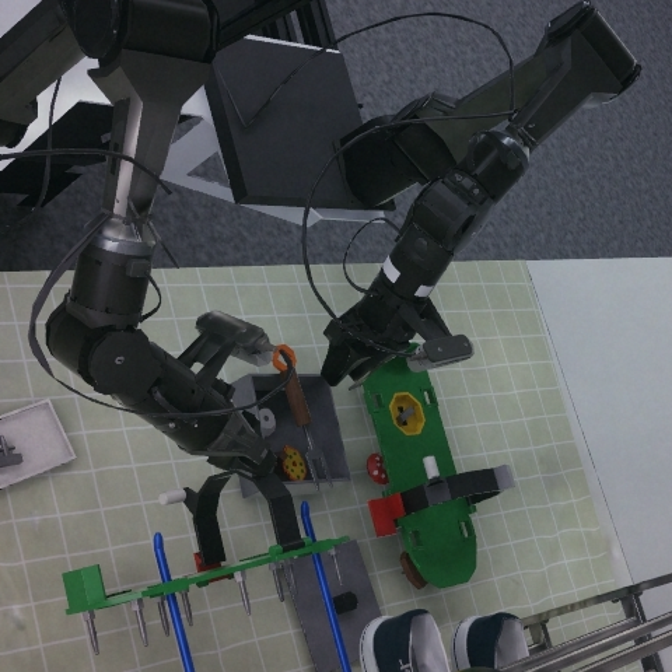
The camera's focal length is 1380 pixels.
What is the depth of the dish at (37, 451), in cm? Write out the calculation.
True size ≈ 6.5 cm
Edges: (13, 411), (39, 474)
Apparent size = √((39 - 13)² + (474 - 411)²) = 68 px
Distance = focal length × true size / apparent size = 1380 × 6.5 / 68 = 131.9 cm
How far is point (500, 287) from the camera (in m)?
1.906
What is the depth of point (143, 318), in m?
1.118
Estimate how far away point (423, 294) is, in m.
1.403
